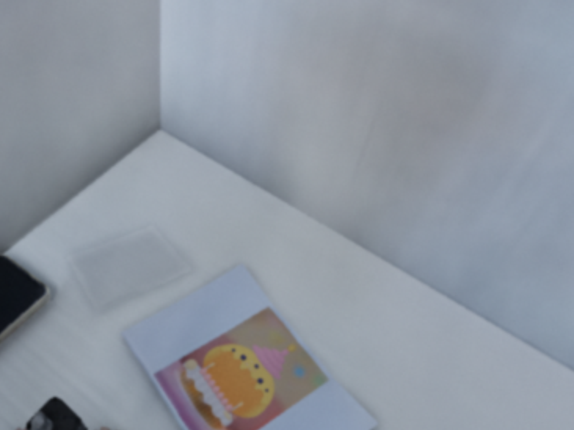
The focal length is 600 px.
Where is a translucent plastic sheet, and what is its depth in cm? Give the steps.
Position in the image: (118, 276)
Opposite edges: (82, 285), (169, 244)
Size in the image = sqrt((169 - 82)^2 + (285 - 244)^2) = 96 px
Actual size: about 10.5 cm
Depth = focal length * actual size / size in the image = 600 * 10.5 / 96 = 65.6 cm
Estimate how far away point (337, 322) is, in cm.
62.3
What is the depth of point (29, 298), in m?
0.599
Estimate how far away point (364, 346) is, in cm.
60.8
